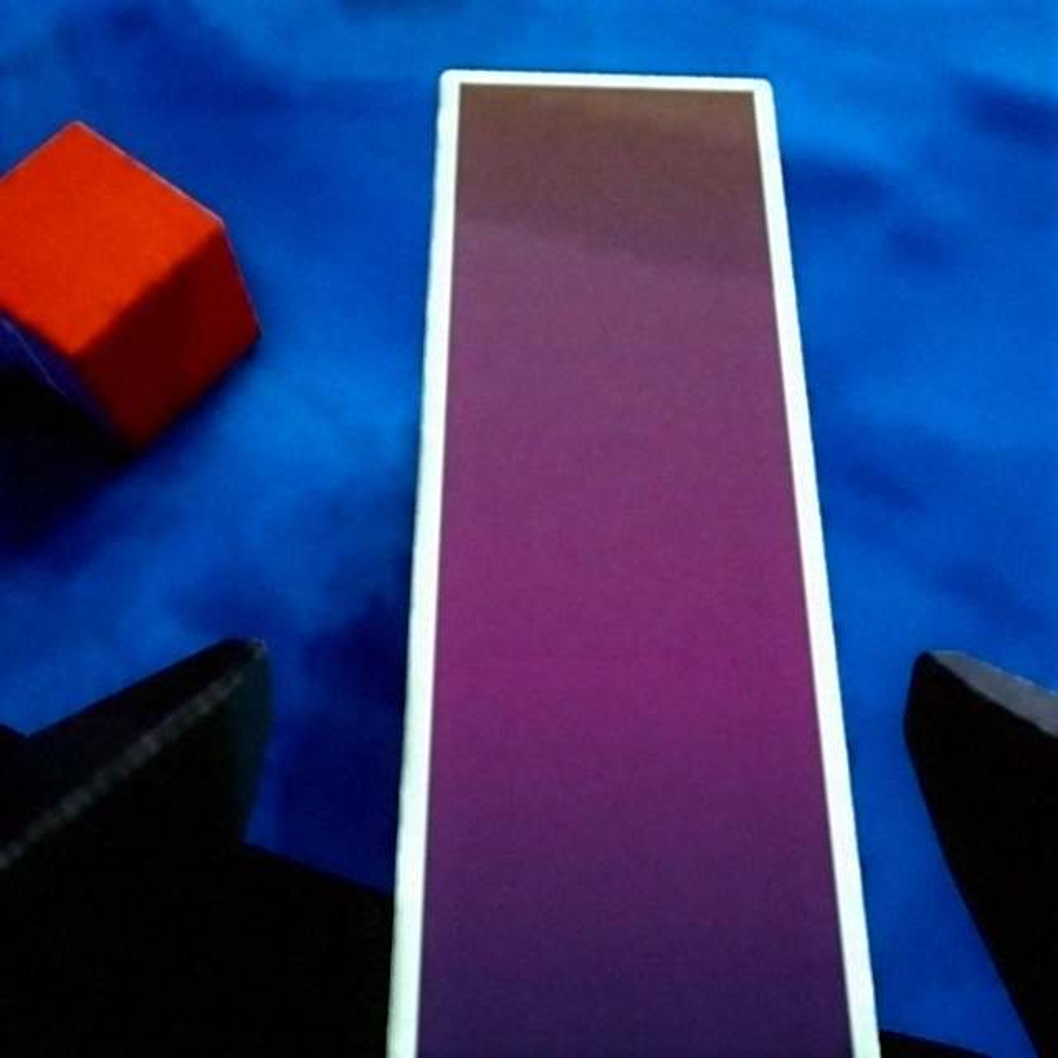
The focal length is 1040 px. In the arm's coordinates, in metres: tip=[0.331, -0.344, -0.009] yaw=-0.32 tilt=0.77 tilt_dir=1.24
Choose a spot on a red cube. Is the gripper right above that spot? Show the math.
Red cube: pixel (81, 219)
Where the gripper would land: (564, 768)
Offset right in the image ~ -0.070 m
Offset up in the image ~ 0.072 m
Image right, in the arm's axes = (cos(yaw), sin(yaw)) = (cos(-0.32), sin(-0.32)) = (0.949, -0.315)
Image up, in the arm's axes = (-sin(yaw), cos(yaw)) = (0.315, 0.949)
Move = offset right * image right + offset up * image up = -0.070 * (0.949, -0.315) + 0.072 * (0.315, 0.949) = (-0.044, 0.090) m
Target = tip + move = (0.331, -0.344) + (-0.044, 0.090) = (0.287, -0.254) m
Length of the move = sqrt((-0.044)**2 + 0.090**2) = 0.100 m
Lined up (within 0.02 m)? 0.100 >= 0.02, so no
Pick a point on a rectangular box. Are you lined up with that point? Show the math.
Rectangular box: pixel (658, 328)
Where the gripper would land: (564, 768)
Offset right in the image ~ 0.006 m
Offset up in the image ~ 0.033 m
Image right, in the arm's axes = (cos(yaw), sin(yaw)) = (cos(-0.32), sin(-0.32)) = (0.949, -0.315)
Image up, in the arm's axes = (-sin(yaw), cos(yaw)) = (0.315, 0.949)
Move = offset right * image right + offset up * image up = 0.006 * (0.949, -0.315) + 0.033 * (0.315, 0.949) = (0.016, 0.029) m
Target = tip + move = (0.331, -0.344) + (0.016, 0.029) = (0.347, -0.315) m
Length of the move = sqrt(0.016**2 + 0.029**2) = 0.033 m
Lined up (within 0.02 m)? 0.033 >= 0.02, so no
